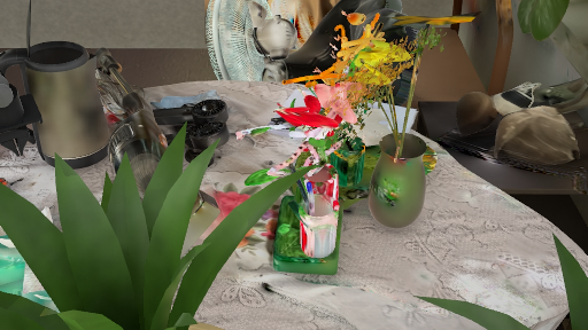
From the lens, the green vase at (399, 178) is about 3.5 ft away.
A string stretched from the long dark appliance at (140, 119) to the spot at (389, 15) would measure 2.5 ft.
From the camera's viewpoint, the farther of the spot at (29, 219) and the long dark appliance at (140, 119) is the long dark appliance at (140, 119).
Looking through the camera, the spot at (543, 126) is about 5.7 ft away.
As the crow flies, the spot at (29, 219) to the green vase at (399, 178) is 2.3 ft.
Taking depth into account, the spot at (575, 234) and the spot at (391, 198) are 3.4 ft apart.
